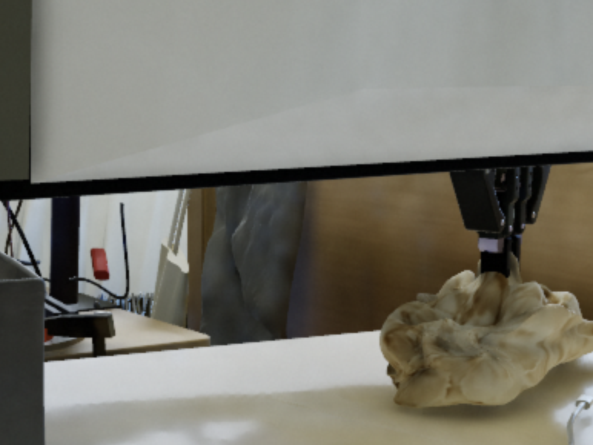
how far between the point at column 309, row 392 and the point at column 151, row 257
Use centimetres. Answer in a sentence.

The point at column 151, row 257 lies at a distance from the point at column 309, row 392 of about 158.5 centimetres.

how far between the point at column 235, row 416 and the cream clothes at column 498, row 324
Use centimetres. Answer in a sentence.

The cream clothes at column 498, row 324 lies at a distance from the point at column 235, row 416 of about 19.7 centimetres.

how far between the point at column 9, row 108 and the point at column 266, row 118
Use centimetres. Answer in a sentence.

The point at column 266, row 118 lies at a distance from the point at column 9, row 108 of about 10.0 centimetres.

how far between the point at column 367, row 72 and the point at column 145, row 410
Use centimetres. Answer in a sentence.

The point at column 145, row 410 lies at a distance from the point at column 367, row 72 of about 49.4 centimetres.

